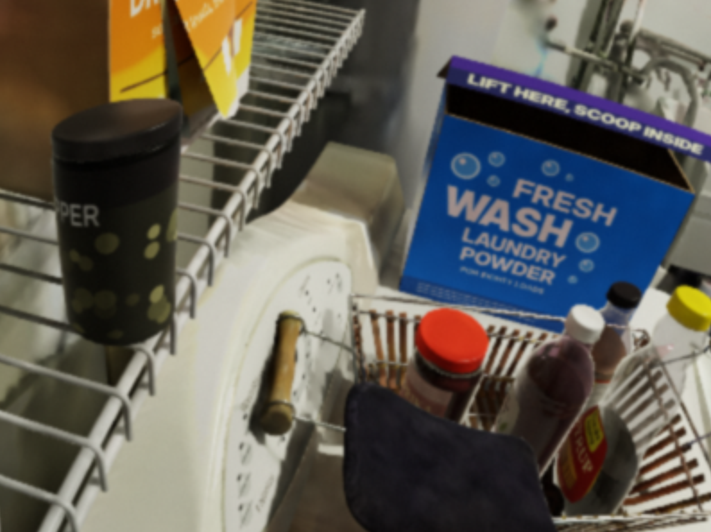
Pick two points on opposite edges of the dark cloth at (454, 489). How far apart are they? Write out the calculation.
Physical size ≈ 16.7 cm
Edge pixels: (344, 448), (556, 527)
Size in the image = √((556 - 344)² + (527 - 448)²) = 226 px
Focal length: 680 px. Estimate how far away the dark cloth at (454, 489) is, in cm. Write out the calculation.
Distance from the camera = focal length · physical size / size in the image = 680 · 16.7 / 226 = 50.2 cm
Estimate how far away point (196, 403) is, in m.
0.458
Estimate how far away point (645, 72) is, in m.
1.782
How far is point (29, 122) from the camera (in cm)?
28.0
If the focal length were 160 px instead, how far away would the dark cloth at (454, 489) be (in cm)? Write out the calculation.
Distance from the camera = focal length · physical size / size in the image = 160 · 16.7 / 226 = 11.8 cm
